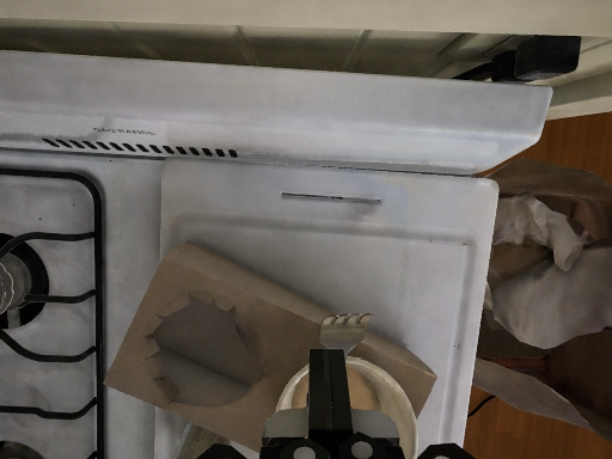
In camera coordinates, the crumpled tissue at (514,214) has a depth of 59.4 cm.
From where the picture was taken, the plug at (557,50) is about 23.7 cm away.
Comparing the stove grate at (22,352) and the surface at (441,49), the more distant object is the stove grate at (22,352).
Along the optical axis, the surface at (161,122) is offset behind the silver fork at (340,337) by 4.5 cm.
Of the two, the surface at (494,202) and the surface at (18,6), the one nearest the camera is the surface at (18,6).
